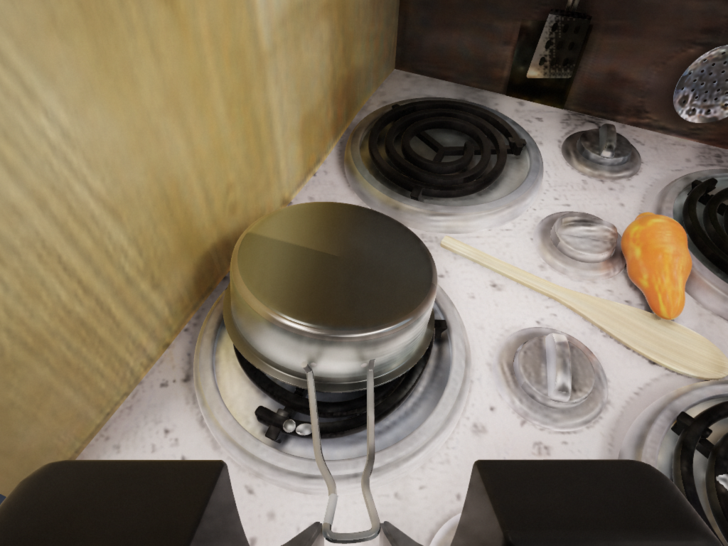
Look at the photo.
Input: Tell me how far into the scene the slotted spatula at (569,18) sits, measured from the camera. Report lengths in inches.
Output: The depth is 12.7 inches.
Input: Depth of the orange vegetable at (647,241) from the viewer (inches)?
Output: Close to 10.0 inches.
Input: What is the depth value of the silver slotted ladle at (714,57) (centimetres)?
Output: Estimated at 30.2 centimetres.
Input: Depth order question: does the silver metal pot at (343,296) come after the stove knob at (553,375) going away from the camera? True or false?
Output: false
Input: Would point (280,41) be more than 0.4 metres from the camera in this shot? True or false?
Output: false
